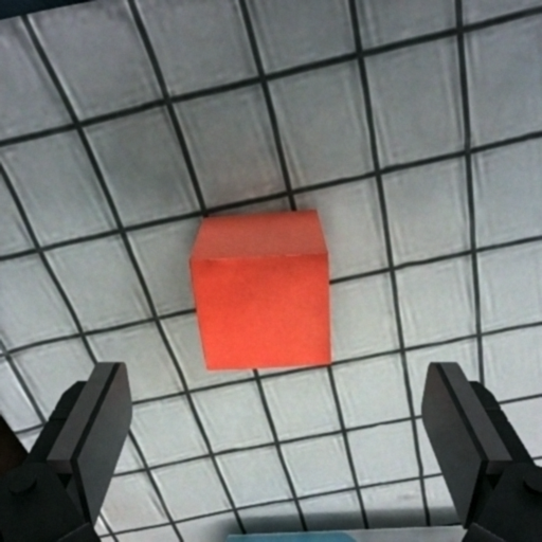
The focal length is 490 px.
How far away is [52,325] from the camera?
240 mm

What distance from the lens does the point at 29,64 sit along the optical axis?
18.5cm

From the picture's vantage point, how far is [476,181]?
0.212 meters

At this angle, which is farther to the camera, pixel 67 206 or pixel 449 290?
pixel 449 290

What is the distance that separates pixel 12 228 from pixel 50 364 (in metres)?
0.074

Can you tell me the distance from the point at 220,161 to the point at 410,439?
7.34 inches

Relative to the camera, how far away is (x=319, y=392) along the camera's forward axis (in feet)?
0.855

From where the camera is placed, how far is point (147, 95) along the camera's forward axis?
0.635ft

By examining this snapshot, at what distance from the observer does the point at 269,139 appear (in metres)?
0.202

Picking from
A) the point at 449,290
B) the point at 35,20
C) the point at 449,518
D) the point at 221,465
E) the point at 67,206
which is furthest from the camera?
the point at 449,518

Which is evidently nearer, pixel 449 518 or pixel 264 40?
pixel 264 40

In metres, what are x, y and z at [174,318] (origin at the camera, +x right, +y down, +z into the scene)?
(-0.047, 0.023, 0.239)

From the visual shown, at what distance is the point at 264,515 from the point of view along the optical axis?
30.3cm

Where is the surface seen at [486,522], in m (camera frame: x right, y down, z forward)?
(0.039, 0.046, 0.090)

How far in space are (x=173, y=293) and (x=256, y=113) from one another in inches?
3.61

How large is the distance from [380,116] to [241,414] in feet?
0.548

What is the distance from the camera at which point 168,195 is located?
212 millimetres
